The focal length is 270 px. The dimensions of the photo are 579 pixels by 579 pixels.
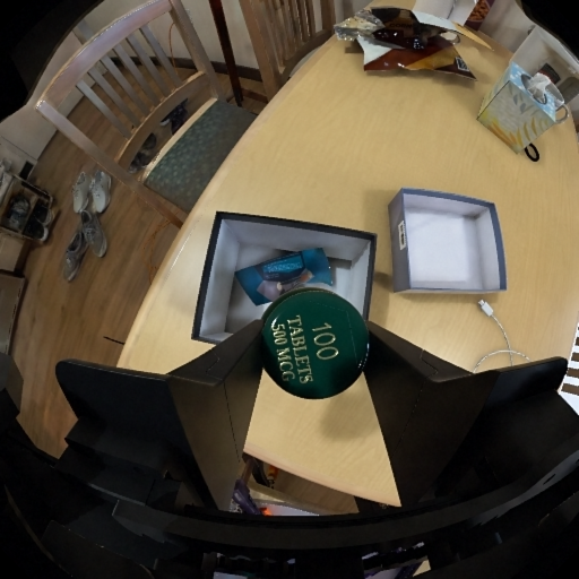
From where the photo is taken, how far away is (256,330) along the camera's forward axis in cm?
9.3

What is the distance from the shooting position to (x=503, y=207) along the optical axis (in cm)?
34.4

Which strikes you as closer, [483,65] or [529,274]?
[529,274]

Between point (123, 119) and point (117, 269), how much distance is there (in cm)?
103.1

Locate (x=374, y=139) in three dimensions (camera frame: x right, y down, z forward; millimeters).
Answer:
(133, -234, 358)

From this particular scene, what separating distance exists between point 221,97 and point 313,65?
0.531m

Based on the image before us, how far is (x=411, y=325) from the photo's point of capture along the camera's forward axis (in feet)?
1.074

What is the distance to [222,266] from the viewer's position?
0.279m

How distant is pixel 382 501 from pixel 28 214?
208.1 cm

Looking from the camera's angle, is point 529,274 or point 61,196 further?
point 61,196

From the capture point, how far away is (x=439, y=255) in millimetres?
334

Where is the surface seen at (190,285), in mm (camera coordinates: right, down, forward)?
(-131, -5, 338)

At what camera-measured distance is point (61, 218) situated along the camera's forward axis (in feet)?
3.877

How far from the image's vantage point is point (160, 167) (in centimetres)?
68.8

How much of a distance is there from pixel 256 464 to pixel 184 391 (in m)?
0.460

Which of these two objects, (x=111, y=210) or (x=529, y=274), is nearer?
(x=529, y=274)

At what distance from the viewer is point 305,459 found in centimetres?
31.0
